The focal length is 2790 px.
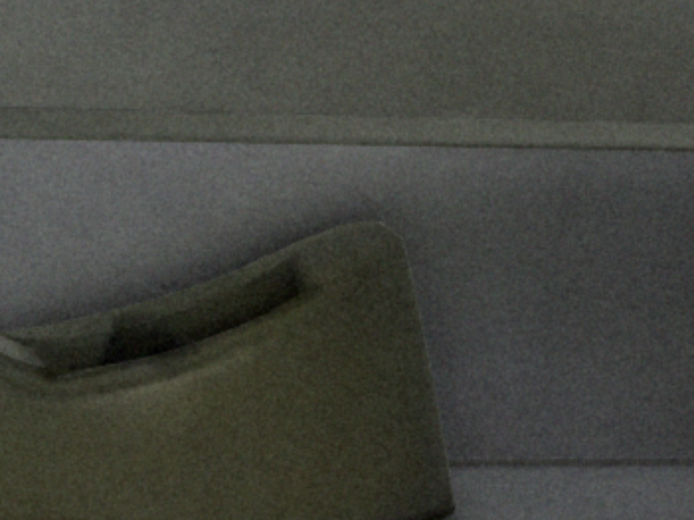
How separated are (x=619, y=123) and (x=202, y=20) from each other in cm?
13.5

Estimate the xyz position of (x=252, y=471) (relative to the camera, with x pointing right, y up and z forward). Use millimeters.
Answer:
(-26, -57, 752)

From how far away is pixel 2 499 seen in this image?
2.395 ft

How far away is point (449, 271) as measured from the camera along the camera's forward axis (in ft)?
2.698

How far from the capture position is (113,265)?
795 mm

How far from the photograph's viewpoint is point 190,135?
31.27 inches

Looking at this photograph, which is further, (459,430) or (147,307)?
(459,430)

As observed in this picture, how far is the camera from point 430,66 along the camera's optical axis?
0.836m

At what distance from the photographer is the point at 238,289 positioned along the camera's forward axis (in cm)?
78.5

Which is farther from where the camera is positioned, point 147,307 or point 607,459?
point 607,459

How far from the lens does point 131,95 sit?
0.814 m

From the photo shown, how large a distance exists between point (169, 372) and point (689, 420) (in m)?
0.190

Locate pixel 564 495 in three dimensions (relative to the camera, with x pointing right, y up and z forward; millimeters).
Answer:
(64, -69, 826)

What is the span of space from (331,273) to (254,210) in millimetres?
44

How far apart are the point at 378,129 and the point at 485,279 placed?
0.054 metres

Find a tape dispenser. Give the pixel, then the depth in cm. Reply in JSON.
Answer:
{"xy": [89, 414], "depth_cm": 73.6}

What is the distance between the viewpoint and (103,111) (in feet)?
2.667
